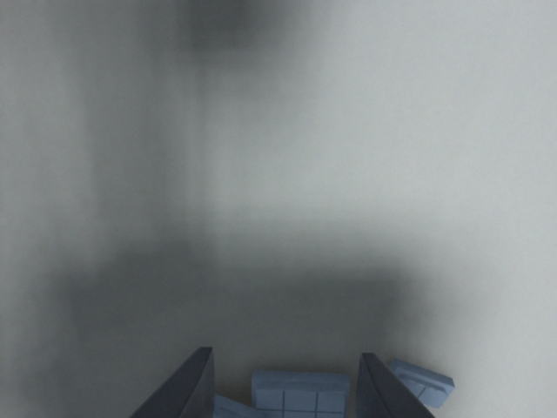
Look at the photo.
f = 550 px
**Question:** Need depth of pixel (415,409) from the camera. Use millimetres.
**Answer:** 84 millimetres

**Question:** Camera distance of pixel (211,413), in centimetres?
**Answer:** 11.2 centimetres

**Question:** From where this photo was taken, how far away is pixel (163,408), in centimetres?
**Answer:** 8.2 centimetres

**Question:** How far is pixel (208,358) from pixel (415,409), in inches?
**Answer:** 1.6 inches

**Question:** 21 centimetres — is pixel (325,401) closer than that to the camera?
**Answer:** Yep

